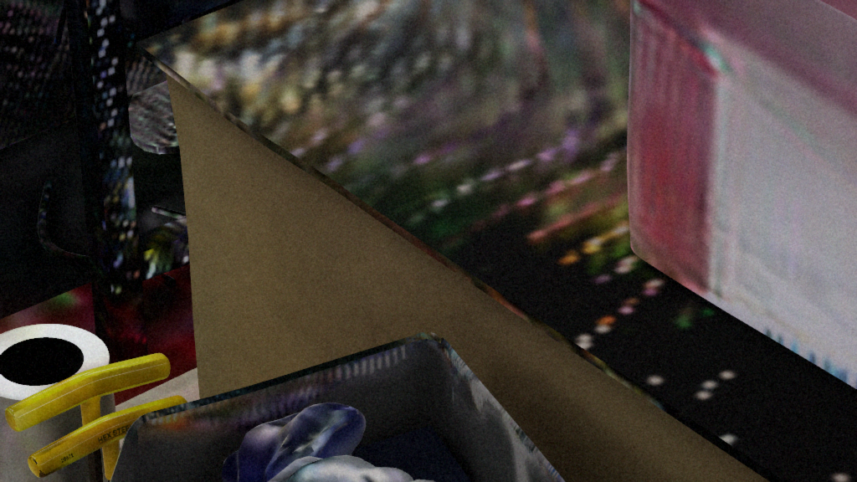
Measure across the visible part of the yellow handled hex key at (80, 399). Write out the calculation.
Real span ≈ 12.4 cm
Edges: (14, 430), (168, 358)
Span in the image = √((168 - 14)² + (430 - 358)²) = 170 px
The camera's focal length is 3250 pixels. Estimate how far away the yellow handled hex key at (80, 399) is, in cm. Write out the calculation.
Depth = focal length × real span / span in the image = 3250 × 12.4 / 170 = 237.1 cm
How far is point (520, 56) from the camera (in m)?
2.383
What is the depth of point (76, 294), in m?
4.318
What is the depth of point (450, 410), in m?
2.130
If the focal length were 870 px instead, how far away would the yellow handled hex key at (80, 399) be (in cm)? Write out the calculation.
Depth = focal length × real span / span in the image = 870 × 12.4 / 170 = 63.5 cm
